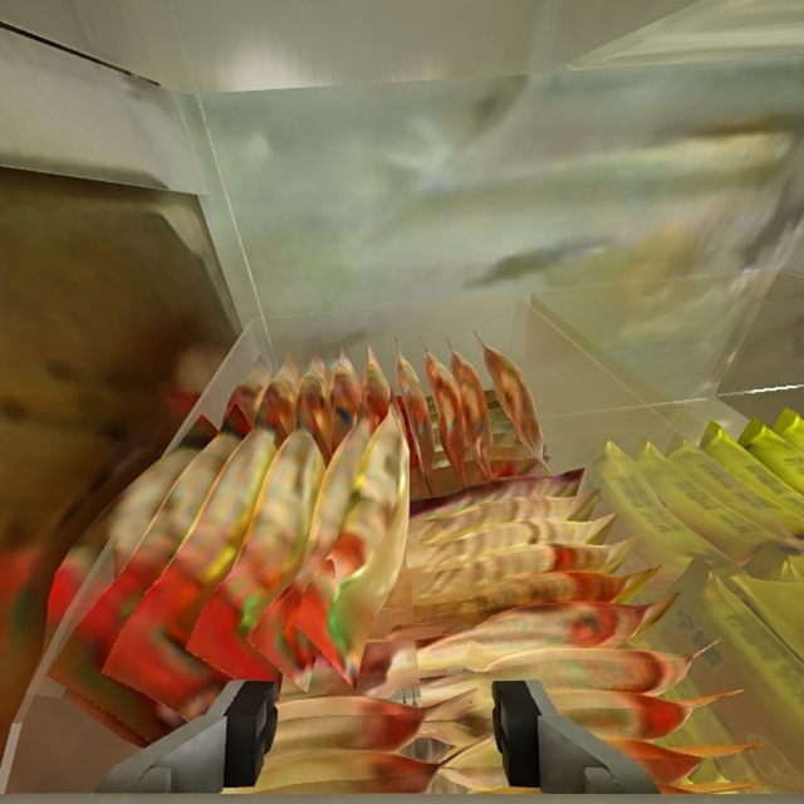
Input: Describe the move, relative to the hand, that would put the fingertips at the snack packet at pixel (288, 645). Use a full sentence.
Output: Using the gripper's own axes, the move from the fingertips to the snack packet at pixel (288, 645) is 3.7 cm left, 0.8 cm up and 1.7 cm forward.
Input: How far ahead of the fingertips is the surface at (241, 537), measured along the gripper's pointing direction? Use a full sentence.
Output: Counting only the direction the gripper points, the surface at (241, 537) is ahead of the jaw tips by 1.1 cm.
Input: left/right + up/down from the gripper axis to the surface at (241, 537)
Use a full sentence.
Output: To line the gripper up with the surface at (241, 537) in its own frame, it should move 5.4 cm left and 4.8 cm up.
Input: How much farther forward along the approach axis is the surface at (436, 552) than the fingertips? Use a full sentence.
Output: In the gripper's forward direction, the gap from the tips to the surface at (436, 552) measures 8.5 cm.
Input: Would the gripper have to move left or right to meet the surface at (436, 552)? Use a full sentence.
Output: To reach the surface at (436, 552), the hand has to go right.
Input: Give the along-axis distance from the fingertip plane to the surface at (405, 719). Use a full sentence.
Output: Counting only the direction the gripper points, the surface at (405, 719) is ahead of the jaw tips by 2.2 cm.
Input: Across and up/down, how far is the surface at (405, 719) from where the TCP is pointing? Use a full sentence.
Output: Lining the jaws up with the surface at (405, 719) requires a translation of 0.7 cm right and 2.2 cm down.
